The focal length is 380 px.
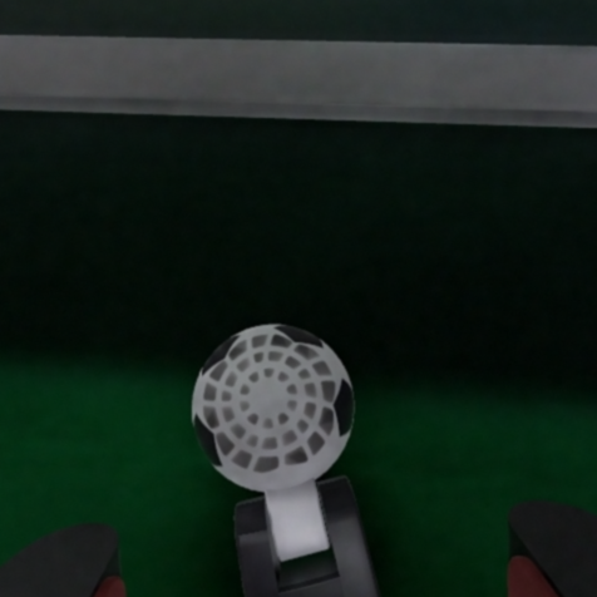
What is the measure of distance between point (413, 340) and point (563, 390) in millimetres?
75

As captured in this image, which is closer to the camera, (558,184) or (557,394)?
(557,394)

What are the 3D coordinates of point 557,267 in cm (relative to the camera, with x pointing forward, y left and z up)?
(21.5, -14.7, 1.7)

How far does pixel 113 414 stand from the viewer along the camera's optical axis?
0.185 metres

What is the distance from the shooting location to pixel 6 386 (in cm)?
19.2

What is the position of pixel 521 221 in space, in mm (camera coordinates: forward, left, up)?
(229, -134, 46)

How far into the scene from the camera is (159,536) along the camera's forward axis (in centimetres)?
16.3

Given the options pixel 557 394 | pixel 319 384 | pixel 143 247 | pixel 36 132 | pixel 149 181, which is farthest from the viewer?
pixel 36 132

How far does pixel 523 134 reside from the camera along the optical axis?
25.8 centimetres

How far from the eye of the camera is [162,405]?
186 mm

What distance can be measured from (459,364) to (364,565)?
0.106 metres

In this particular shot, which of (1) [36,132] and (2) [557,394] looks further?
(1) [36,132]

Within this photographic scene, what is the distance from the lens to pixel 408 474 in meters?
0.171

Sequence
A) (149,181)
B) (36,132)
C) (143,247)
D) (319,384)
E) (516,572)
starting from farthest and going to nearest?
(36,132)
(149,181)
(143,247)
(319,384)
(516,572)

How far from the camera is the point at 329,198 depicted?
23.9cm

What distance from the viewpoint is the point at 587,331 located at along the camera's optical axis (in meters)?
0.198

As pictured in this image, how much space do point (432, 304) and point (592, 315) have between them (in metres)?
0.084

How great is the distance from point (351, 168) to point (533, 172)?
11.6 centimetres

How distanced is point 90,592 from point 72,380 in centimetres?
13.5

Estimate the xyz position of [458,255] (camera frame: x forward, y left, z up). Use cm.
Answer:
(22.0, -9.3, 2.5)

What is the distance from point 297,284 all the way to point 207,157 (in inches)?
4.52

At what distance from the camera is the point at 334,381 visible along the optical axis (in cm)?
13.6

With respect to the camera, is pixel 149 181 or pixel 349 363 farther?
pixel 149 181
